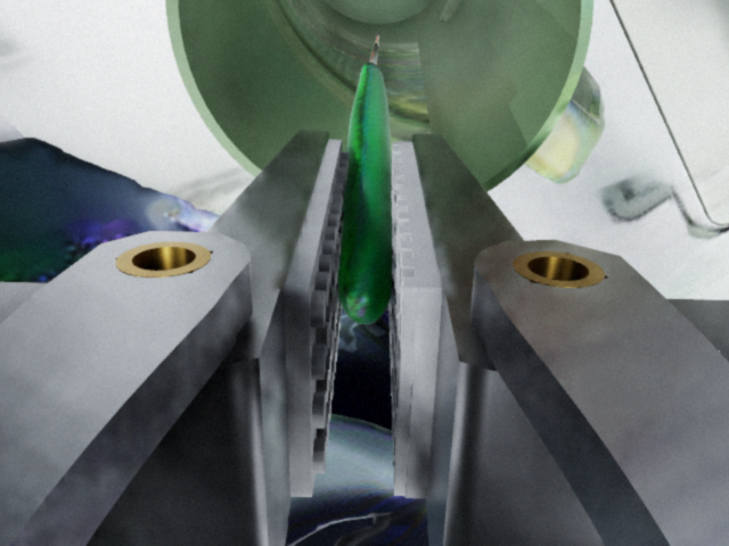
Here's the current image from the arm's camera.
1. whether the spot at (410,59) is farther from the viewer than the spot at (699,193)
No.
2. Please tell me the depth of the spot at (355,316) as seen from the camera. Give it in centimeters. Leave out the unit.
8
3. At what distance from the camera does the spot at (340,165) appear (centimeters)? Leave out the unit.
10
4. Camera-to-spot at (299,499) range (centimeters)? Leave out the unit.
29
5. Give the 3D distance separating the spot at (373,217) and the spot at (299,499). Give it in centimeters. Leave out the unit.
22
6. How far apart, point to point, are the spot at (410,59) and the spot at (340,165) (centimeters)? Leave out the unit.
18
